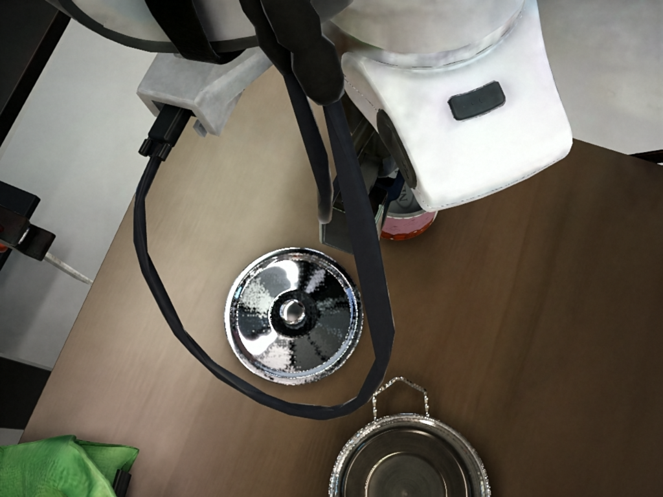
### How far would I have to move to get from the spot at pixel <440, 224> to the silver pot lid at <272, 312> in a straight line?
137 millimeters.

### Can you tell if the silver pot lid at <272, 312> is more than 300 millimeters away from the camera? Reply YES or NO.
YES.

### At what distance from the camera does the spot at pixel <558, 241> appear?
514 millimeters.

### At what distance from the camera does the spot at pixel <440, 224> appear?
520 millimeters.

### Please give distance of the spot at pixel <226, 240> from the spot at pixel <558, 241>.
240 millimeters.

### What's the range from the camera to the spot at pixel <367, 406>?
485 millimeters.

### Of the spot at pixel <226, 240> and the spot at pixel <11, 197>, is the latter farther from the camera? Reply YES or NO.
YES.

